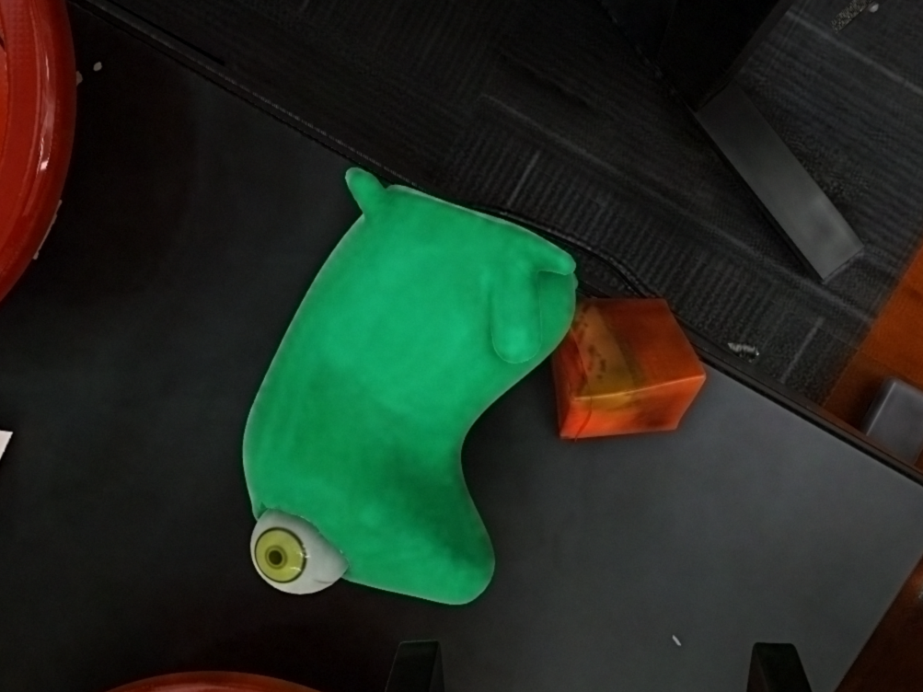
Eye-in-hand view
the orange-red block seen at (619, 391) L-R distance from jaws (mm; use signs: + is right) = 12
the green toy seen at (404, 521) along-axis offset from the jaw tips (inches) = 2.4
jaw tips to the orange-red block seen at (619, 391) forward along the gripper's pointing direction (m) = 0.084
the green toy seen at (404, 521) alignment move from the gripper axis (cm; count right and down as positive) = (-4.7, 1.7)
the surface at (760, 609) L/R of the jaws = right
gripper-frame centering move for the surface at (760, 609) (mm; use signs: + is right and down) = (65, 83)
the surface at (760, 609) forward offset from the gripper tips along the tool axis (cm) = 9.9
